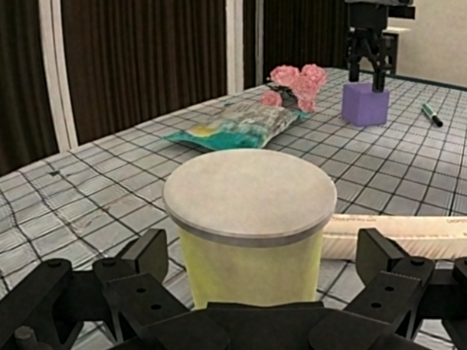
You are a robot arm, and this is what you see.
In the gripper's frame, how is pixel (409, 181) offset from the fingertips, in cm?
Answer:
right: 20.1 / down: 2.9 / forward: 27.0
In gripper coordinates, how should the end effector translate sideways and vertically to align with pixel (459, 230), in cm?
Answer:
right: 19.1 / down: 4.8
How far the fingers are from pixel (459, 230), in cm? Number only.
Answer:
23.2
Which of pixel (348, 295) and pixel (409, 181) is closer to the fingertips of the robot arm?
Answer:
pixel (348, 295)
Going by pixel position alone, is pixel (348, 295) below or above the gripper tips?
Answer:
below
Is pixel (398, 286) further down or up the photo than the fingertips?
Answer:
down
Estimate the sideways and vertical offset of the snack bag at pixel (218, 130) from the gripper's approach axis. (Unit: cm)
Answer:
left: 6.2 / up: 3.5
